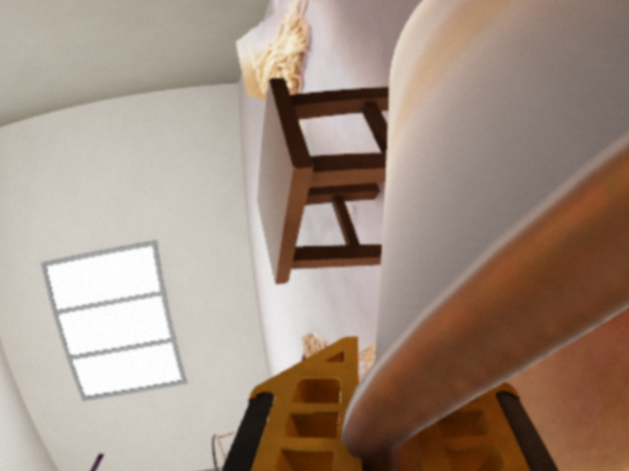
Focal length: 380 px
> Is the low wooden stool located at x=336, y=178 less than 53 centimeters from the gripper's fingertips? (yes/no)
Yes
